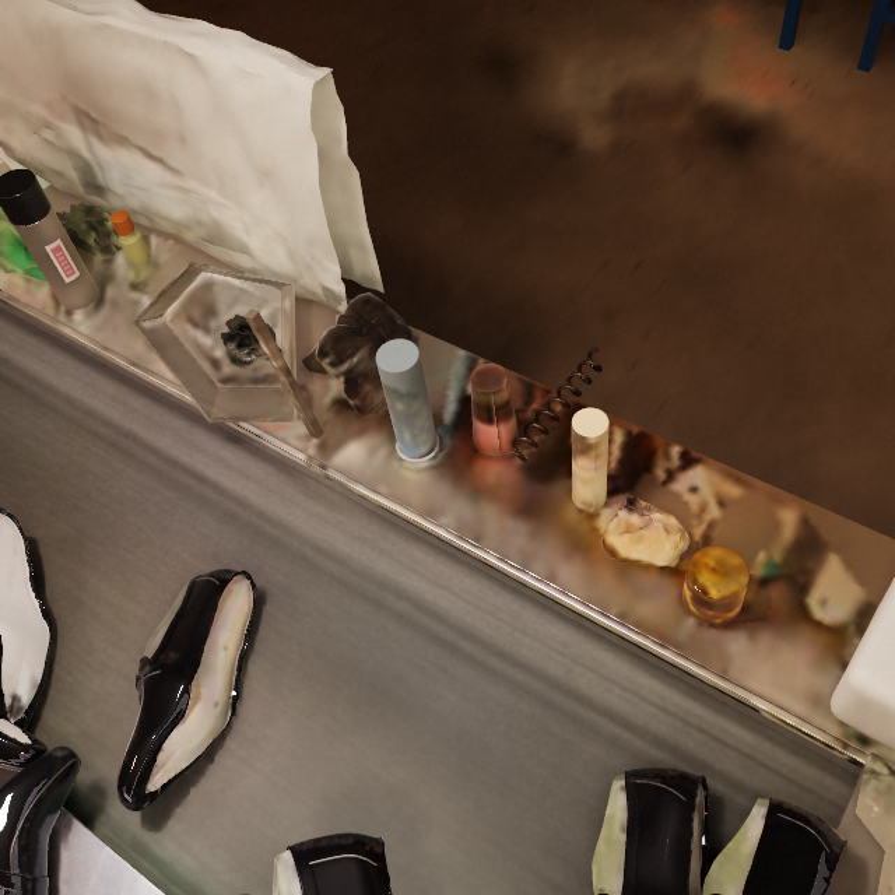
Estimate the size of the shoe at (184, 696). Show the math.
Actual size: about 23.3 cm
Opposite edges: (167, 788), (209, 572)
Apparent size = sqrt((209 - 167)^2 + (788 - 572)^2) = 220 px
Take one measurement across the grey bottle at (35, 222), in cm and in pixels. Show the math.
Actual size: about 22.0 cm
Opposite edges: (7, 172), (84, 307)
Apparent size = sqrt((84 - 7)^2 + (307 - 172)^2) = 155 px
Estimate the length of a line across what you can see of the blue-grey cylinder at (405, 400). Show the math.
Actual size: about 4.9 cm
Opposite edges: (387, 405), (427, 396)
Apparent size = sqrt((427 - 387)^2 + (405 - 396)^2) = 41 px
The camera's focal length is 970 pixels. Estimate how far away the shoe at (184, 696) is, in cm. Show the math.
Distance from the camera = focal length * actual size / apparent size = 970 * 23.3 / 220 = 102.7 cm
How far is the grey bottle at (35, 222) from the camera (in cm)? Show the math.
Distance from the camera = focal length * actual size / apparent size = 970 * 22.0 / 155 = 137.7 cm
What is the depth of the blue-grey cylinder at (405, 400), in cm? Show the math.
Distance from the camera = focal length * actual size / apparent size = 970 * 4.9 / 41 = 115.9 cm
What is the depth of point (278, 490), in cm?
122.7
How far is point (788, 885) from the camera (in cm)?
82.0
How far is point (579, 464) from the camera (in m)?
1.080
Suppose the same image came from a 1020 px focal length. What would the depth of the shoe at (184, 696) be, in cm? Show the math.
Distance from the camera = focal length * actual size / apparent size = 1020 * 23.3 / 220 = 108.0 cm
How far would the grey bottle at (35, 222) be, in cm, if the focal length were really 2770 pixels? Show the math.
Distance from the camera = focal length * actual size / apparent size = 2770 * 22.0 / 155 = 393.2 cm
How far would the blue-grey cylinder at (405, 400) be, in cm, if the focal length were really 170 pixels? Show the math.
Distance from the camera = focal length * actual size / apparent size = 170 * 4.9 / 41 = 20.3 cm
